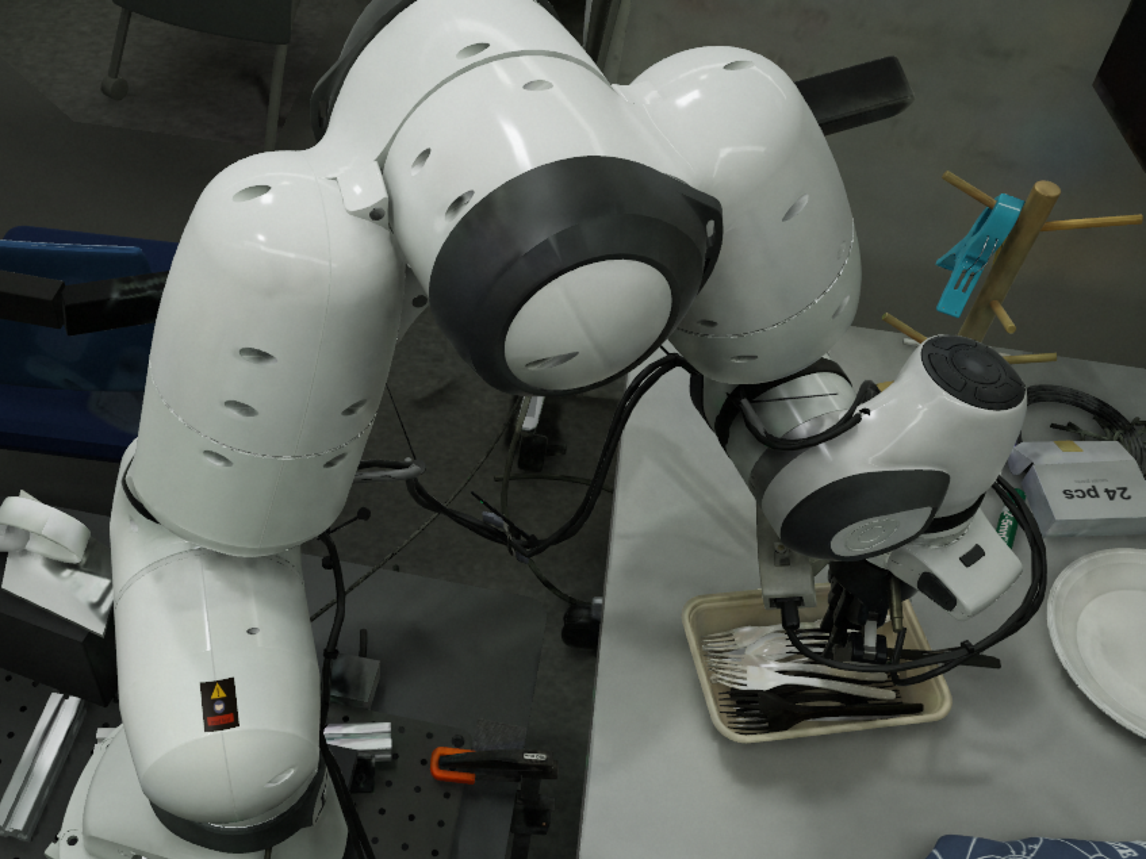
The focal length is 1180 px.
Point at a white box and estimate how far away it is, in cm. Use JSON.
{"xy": [1112, 480], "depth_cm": 125.1}
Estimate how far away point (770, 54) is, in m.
1.79
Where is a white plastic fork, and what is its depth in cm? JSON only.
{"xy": [754, 681], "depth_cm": 108.9}
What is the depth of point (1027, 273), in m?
2.01
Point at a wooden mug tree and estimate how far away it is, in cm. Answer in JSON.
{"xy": [1008, 260], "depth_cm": 110.7}
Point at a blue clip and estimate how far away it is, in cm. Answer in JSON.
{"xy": [953, 299], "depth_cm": 112.9}
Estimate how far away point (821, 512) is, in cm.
74.7
